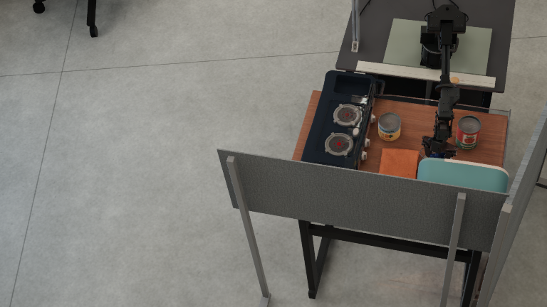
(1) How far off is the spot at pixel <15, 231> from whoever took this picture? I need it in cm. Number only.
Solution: 302
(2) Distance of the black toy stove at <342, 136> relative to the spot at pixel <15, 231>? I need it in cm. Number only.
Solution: 151
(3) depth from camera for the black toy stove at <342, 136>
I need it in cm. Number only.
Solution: 221
